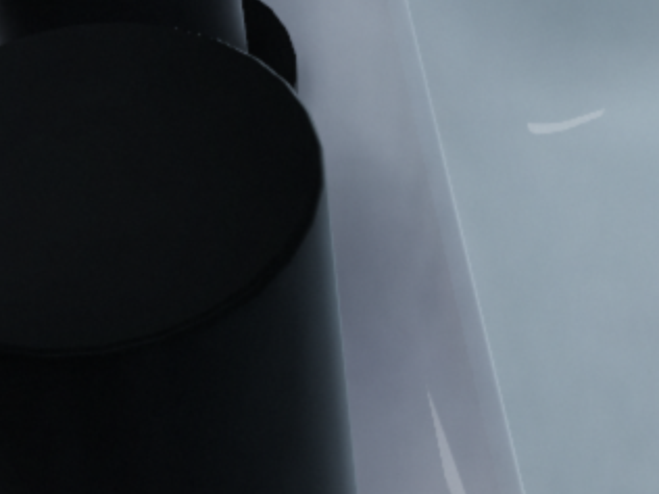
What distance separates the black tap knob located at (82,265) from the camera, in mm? Looks like 162 mm.
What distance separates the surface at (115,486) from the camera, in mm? Looks like 168 mm.
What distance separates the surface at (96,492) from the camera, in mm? Looks like 169 mm.
